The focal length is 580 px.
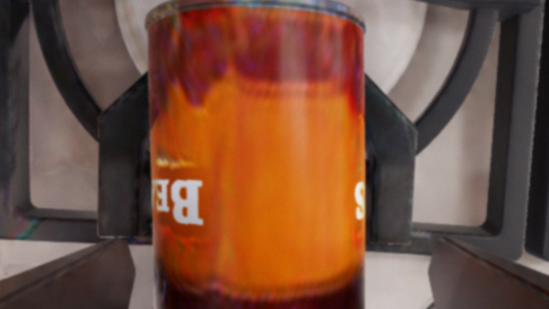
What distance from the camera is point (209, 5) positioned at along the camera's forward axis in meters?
0.102

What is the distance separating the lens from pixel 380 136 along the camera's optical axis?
0.456 feet

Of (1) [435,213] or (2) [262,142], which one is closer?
(2) [262,142]

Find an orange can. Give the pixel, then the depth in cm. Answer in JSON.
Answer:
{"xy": [288, 241], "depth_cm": 10.1}

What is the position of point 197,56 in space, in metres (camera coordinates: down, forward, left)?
(-0.017, 0.103, 0.014)

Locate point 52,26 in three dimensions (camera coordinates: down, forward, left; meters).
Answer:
(-0.031, 0.143, 0.054)

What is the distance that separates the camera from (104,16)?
15.7cm

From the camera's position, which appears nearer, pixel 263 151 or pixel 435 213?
pixel 263 151

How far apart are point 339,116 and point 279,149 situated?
1.4 centimetres

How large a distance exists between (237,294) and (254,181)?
0.020 metres

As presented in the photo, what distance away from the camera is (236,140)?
101 millimetres

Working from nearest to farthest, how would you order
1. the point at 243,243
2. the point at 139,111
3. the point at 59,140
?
the point at 243,243
the point at 139,111
the point at 59,140

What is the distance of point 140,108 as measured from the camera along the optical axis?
13.9 centimetres

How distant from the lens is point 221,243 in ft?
0.331

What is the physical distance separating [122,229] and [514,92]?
10.3 centimetres

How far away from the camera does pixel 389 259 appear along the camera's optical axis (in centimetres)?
16.1

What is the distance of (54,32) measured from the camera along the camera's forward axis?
0.470 feet
